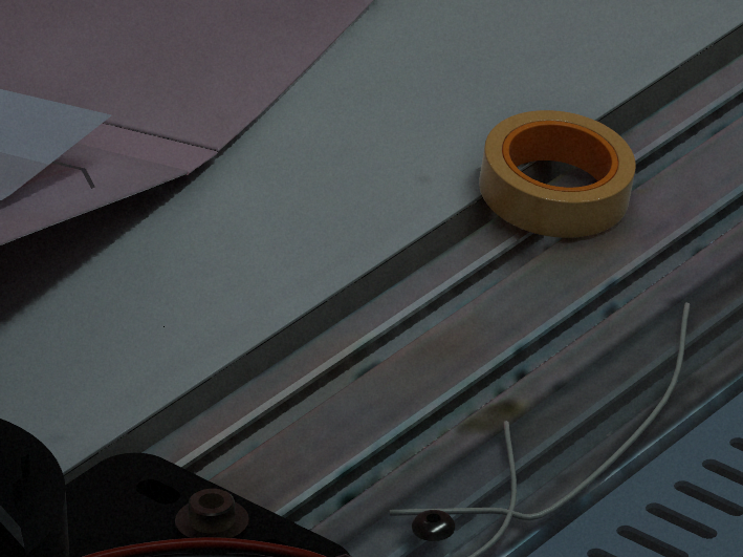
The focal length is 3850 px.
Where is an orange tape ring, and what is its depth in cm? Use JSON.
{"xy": [536, 215], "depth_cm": 95.7}
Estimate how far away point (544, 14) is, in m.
1.049
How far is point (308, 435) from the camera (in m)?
0.889
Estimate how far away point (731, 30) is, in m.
1.045
